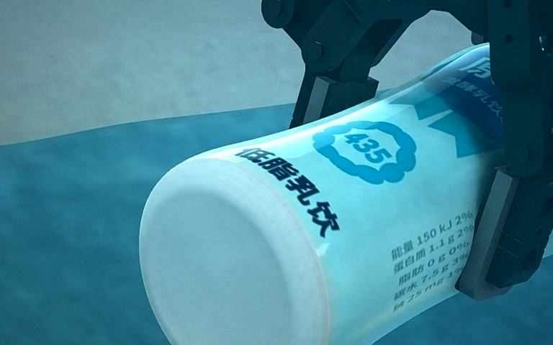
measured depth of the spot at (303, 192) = 0.426 m
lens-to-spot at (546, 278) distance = 0.800 m
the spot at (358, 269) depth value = 0.429 m
